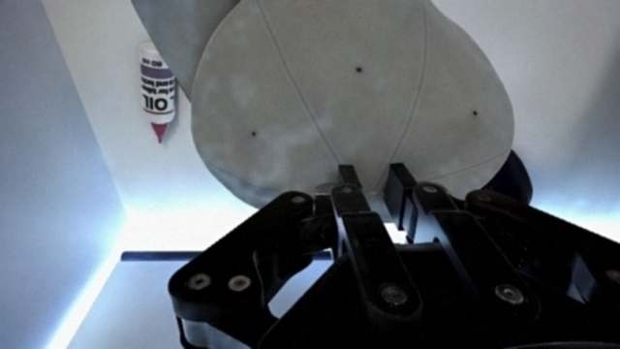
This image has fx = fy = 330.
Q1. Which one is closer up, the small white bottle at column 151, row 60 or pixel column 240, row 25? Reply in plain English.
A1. pixel column 240, row 25

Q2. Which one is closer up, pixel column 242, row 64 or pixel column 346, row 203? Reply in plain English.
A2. pixel column 346, row 203

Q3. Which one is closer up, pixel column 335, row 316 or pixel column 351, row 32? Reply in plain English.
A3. pixel column 335, row 316

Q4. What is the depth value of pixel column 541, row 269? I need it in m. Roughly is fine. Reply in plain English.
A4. It's about 0.11 metres away.

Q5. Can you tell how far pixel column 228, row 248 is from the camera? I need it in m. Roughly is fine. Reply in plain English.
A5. Looks like 0.09 metres.

